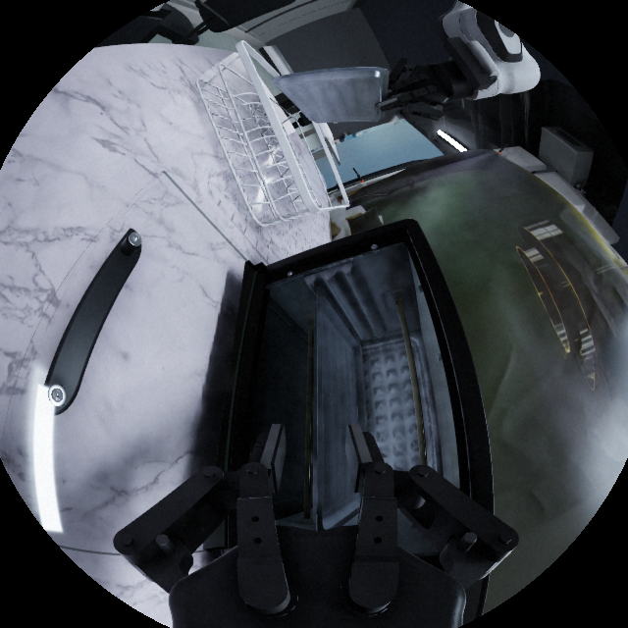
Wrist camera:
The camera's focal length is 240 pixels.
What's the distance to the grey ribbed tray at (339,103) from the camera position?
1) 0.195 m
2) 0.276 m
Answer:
2)
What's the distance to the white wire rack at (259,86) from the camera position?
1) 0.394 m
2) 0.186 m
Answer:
2)
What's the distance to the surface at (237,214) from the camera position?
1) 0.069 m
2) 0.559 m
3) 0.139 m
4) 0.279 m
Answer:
4)
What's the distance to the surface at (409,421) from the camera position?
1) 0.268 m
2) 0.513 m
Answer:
1)
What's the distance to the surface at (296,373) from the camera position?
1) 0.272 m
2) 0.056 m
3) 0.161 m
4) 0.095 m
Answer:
1)
